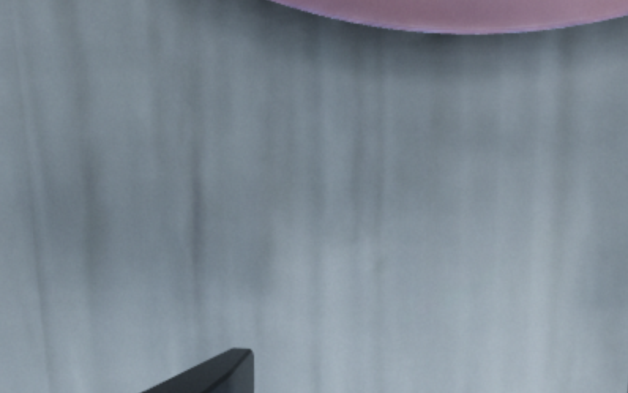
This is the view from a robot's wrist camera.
What distance separates the spot at (292, 166) from the camera? Answer: 12.6 cm.
I'm trying to tell which is farther from the camera, the spot at (358, 343) or the spot at (220, 384). Answer: The spot at (358, 343).
Give me the depth of the spot at (527, 352). Answer: 12.6 cm.
Please compute the straight-line distance between the spot at (82, 171) and the spot at (407, 240). Answer: 7.9 cm.
Estimate how far from the lens the spot at (407, 240) is. Answer: 12.5 cm.
